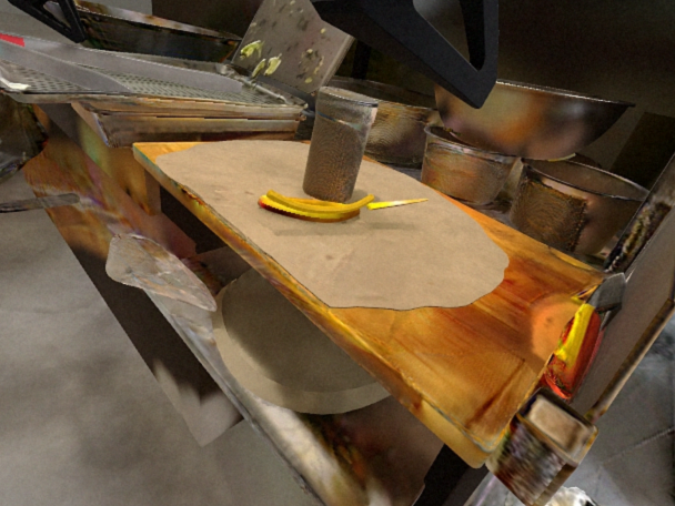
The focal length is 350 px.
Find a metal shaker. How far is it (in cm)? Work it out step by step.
Pixel: (349, 129)
Edge pixels: (310, 141), (364, 150)
Size in pixels = √((364 - 310)² + (150 - 141)²) = 55 px
Actual size ≈ 5.8 cm
Depth = focal length × actual size / size in pixels = 350 × 5.8 / 55 = 36.9 cm
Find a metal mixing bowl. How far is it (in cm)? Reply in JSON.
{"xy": [535, 107], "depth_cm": 42.2}
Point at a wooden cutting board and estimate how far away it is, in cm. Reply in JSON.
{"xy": [441, 364], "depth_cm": 22.4}
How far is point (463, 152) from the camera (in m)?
0.496
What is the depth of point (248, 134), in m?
0.558
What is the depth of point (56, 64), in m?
0.458
